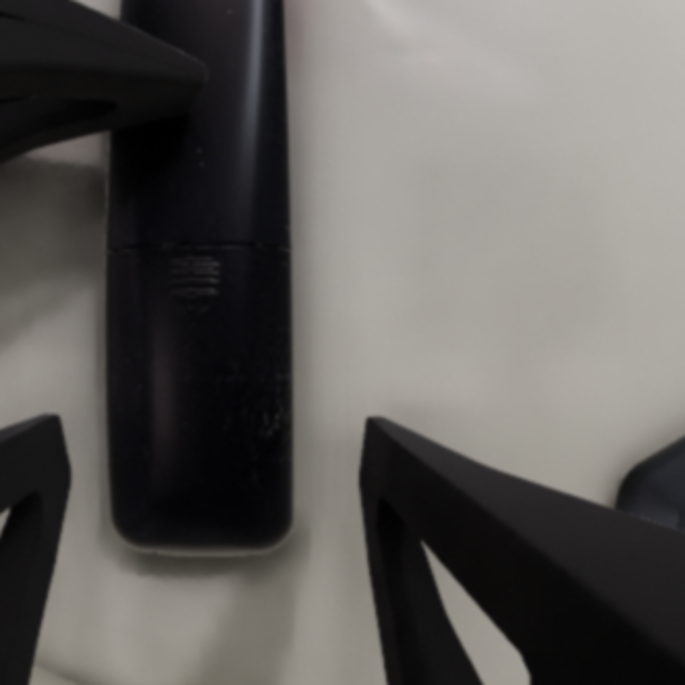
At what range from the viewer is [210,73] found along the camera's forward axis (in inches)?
3.93

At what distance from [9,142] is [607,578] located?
108 millimetres

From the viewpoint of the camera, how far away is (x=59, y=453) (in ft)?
0.273

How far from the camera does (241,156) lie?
0.100 m

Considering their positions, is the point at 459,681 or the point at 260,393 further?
the point at 260,393

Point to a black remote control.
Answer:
[162,169]

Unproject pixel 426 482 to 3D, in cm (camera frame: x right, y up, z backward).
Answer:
(1.0, -1.6, -6.2)

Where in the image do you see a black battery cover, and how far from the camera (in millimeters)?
[225,374], 96 millimeters

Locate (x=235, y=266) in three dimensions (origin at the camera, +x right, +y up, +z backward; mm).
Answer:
(-19, 14, -98)

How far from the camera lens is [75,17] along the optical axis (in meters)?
0.066

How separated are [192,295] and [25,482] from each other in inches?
1.73

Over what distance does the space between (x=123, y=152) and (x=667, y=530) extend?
0.346ft

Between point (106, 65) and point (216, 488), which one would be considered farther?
point (216, 488)

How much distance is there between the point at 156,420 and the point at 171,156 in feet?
0.163

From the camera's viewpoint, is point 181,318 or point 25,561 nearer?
point 25,561

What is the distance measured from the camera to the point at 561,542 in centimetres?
3.9

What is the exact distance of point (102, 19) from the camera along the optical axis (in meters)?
0.070

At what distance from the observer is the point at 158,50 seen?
0.256ft

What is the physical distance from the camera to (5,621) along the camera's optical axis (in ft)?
0.200
